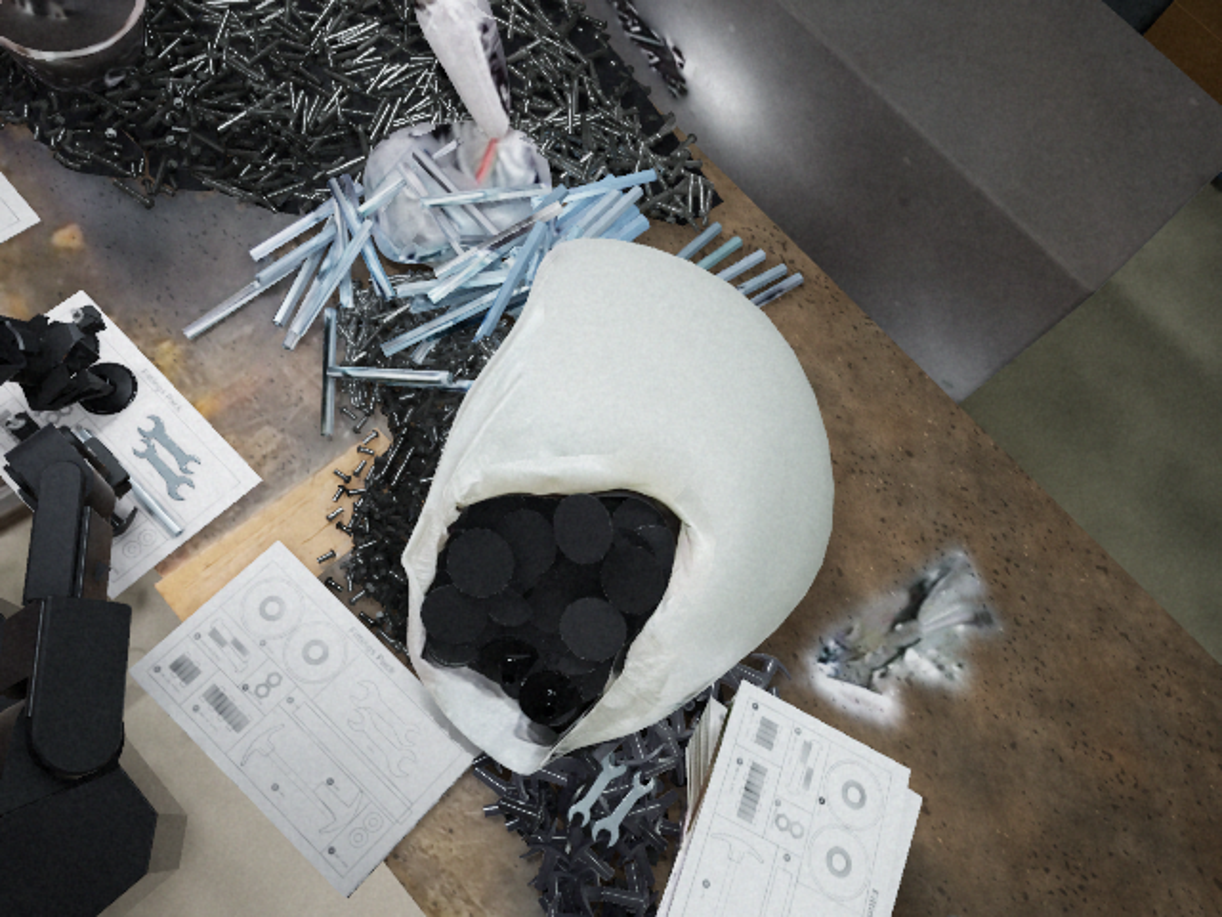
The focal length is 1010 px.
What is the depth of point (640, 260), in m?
1.215
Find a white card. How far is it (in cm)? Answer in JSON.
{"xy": [384, 746], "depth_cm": 121.6}
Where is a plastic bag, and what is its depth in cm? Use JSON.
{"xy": [472, 73], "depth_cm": 139.7}
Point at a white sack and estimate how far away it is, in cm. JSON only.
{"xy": [627, 413], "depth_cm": 106.8}
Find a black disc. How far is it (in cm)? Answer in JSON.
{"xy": [508, 671], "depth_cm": 116.9}
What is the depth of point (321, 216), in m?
1.440
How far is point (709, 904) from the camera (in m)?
1.011
